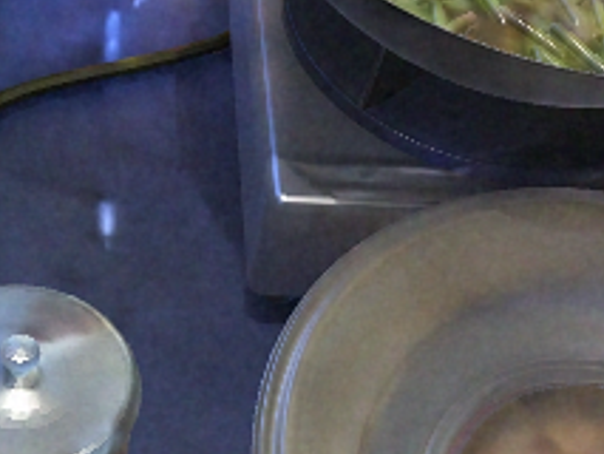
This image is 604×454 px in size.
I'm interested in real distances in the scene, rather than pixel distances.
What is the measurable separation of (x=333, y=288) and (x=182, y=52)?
314 mm

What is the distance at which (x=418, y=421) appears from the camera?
704mm

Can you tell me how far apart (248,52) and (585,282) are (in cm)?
24.8

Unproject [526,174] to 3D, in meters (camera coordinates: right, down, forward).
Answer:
(0.120, -0.028, 0.811)

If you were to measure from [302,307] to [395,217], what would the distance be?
0.402ft

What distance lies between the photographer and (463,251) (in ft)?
2.413

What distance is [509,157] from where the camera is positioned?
2.692 ft

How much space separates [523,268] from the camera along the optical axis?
749mm

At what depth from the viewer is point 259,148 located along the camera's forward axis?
819 mm

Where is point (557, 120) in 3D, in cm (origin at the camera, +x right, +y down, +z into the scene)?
(14.3, -6.0, 85.0)

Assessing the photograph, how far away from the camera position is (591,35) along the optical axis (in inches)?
32.03

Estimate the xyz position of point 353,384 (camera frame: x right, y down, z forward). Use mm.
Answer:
(23, 71, 685)

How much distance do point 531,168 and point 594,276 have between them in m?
0.081

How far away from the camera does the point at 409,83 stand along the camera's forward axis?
2.778 feet

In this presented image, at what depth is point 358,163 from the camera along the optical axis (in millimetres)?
805

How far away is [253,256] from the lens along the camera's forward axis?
823 mm

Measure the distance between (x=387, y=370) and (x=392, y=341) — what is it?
0.55 inches

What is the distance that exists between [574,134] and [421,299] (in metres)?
0.177
